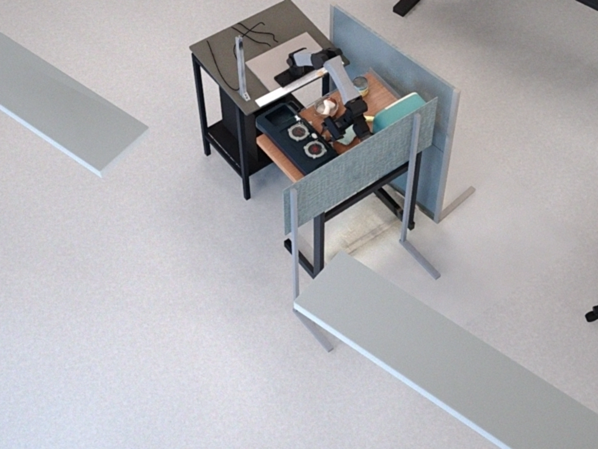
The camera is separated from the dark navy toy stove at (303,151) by 4.45 m.
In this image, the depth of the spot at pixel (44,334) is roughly 4.85 m.
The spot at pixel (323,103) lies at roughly 4.65 m from the camera.
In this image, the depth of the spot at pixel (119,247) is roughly 5.11 m.
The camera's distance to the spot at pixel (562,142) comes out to 5.43 m.
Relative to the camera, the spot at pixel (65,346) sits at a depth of 4.82 m.
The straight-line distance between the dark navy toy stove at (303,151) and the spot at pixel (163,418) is 1.25 m.
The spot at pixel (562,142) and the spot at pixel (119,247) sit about 2.20 m from each other.
